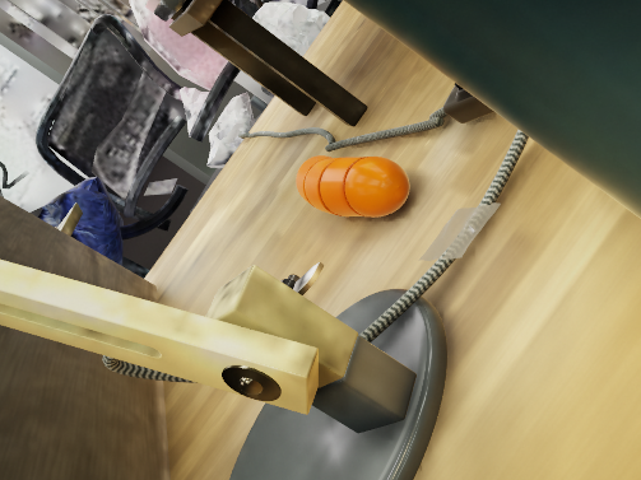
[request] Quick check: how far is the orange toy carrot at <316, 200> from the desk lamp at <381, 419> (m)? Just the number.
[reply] 0.207
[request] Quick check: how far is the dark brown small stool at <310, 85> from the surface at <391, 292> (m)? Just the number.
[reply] 0.260
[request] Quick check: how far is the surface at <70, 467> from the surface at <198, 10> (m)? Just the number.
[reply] 0.298
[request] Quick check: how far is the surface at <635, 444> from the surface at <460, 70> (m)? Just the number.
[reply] 0.107
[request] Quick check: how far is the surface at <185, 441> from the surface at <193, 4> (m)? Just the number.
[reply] 0.283
